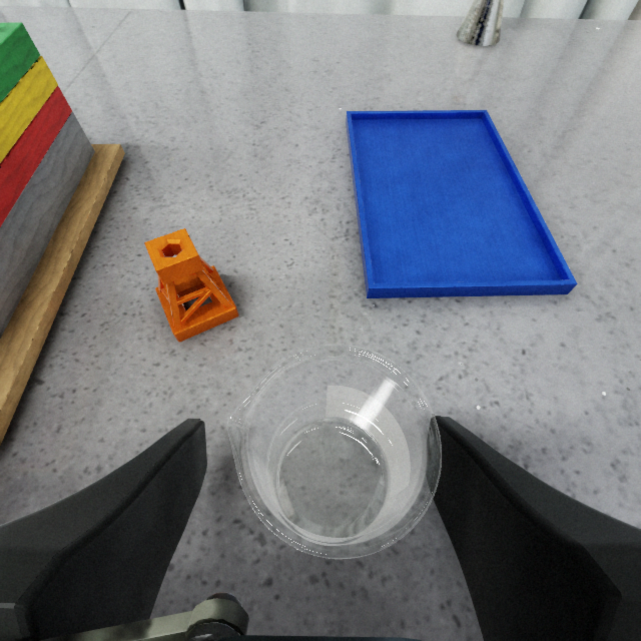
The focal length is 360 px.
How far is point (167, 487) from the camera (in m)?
0.10
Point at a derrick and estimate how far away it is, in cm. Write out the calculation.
Position in the image: (189, 284)
Edge pixels: (167, 234), (208, 329)
Size in the image = √((208 - 167)² + (329 - 234)²) = 103 px
Real size ≈ 4.5 cm
Depth = focal length · real size / size in the image = 360 · 4.5 / 103 = 15.7 cm
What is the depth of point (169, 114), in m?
0.27
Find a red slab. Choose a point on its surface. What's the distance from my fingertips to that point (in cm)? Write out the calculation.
Where the fingertips would meet: pixel (319, 437), depth ≈ 12.4 cm
Red slab: pixel (12, 173), depth ≈ 16.5 cm
Ahead = object depth - fingertip depth = 16.5 - 12.4 = 4.1 cm
Right of the fingertips ≈ -14.0 cm
Down from the fingertips ≈ -10.7 cm
Straight-line distance = √(ahead² + right² + down²) = √(4.1² + (-14.0)² + (-10.7)²) = 18.1 cm
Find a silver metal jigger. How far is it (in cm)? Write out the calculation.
Position in the image: (479, 32)
Edge pixels: (462, 20), (501, 24)
Size in the image = √((501 - 462)² + (24 - 20)²) = 39 px
Real size ≈ 3.5 cm
Depth = focal length · real size / size in the image = 360 · 3.5 / 39 = 32.3 cm
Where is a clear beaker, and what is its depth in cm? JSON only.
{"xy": [352, 430], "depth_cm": 11.9}
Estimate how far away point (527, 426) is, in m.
0.15
